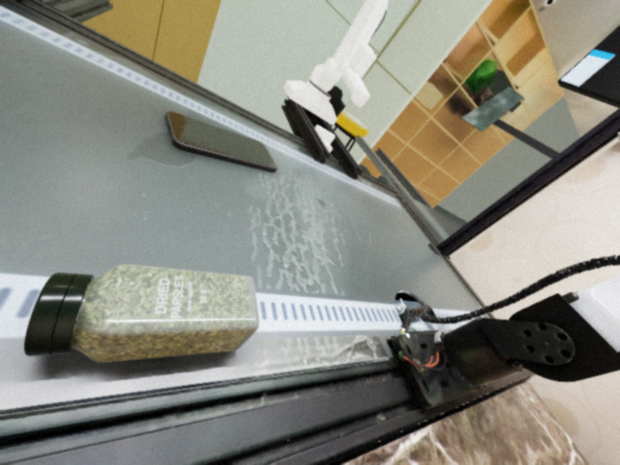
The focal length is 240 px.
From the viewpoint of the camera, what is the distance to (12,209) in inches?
6.13

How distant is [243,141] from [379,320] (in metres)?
0.34

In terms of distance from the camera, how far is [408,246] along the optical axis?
0.53 meters

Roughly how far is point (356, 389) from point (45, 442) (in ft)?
0.67

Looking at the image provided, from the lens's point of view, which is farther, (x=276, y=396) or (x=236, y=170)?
(x=236, y=170)

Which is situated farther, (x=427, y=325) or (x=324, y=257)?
(x=427, y=325)

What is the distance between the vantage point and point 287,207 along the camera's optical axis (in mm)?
349

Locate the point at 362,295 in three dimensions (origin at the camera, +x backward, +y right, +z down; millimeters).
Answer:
(-309, 69, 83)

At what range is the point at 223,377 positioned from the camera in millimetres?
159

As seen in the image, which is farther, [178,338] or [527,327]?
[527,327]

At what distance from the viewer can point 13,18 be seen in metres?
0.29

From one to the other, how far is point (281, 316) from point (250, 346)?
0.04 m

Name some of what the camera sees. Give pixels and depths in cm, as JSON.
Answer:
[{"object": "phone", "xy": [195, 142], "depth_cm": 31.0}]

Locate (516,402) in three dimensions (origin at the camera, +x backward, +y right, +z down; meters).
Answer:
(-0.355, 0.310, 0.255)

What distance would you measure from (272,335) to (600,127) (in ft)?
2.23

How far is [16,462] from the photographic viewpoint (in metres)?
0.10

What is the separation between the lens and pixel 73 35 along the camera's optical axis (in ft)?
1.10

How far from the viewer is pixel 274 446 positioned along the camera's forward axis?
0.530ft
